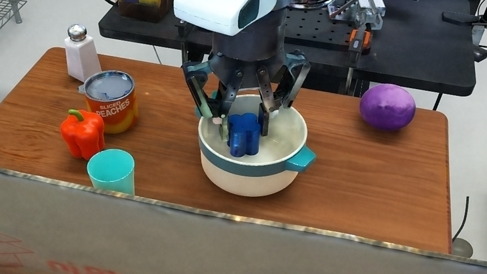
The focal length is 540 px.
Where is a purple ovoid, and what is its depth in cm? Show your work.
Position in the image: (397, 106)
Endpoints: (359, 107), (415, 107)
Apparent size = 415 - 359 = 56 px
Actual size: about 6.9 cm
Depth = focal length * actual size / apparent size = 540 * 6.9 / 56 = 66.5 cm
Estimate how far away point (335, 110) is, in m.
0.742
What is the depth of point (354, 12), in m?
0.876
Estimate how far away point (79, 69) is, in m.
0.764
